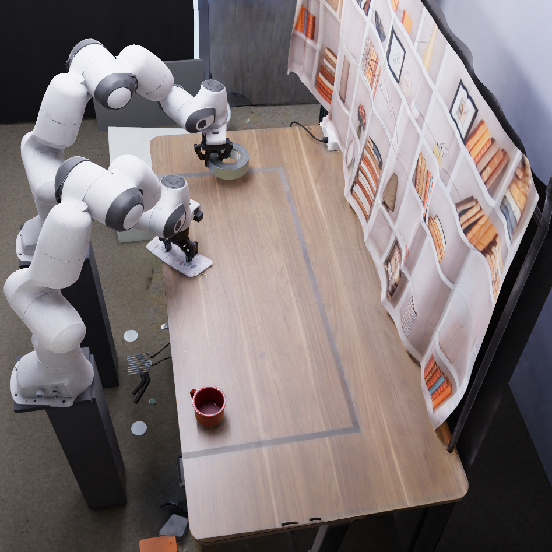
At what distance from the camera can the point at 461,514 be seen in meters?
2.67

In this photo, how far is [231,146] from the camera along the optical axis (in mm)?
2340

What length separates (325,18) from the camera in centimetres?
245.0

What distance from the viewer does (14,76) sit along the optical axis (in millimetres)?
3569

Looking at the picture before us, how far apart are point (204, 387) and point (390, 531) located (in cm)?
117.5

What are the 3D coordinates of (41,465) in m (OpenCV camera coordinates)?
(-0.909, 0.734, 2.670)

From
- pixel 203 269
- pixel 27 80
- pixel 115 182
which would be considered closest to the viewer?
pixel 115 182

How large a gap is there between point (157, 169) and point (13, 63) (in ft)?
5.13

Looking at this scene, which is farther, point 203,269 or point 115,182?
point 203,269

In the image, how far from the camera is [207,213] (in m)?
2.35

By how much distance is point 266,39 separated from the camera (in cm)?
371.3

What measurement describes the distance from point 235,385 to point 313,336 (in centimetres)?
28.6

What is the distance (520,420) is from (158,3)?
2.57 meters

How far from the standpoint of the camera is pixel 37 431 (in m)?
2.75

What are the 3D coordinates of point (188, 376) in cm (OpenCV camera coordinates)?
(-25.0, 28.8, 197.2)

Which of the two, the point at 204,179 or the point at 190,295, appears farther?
the point at 204,179

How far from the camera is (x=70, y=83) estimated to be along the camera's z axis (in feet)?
5.78

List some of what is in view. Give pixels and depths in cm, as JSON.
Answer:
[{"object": "red cup", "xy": [208, 397], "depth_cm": 191.0}]
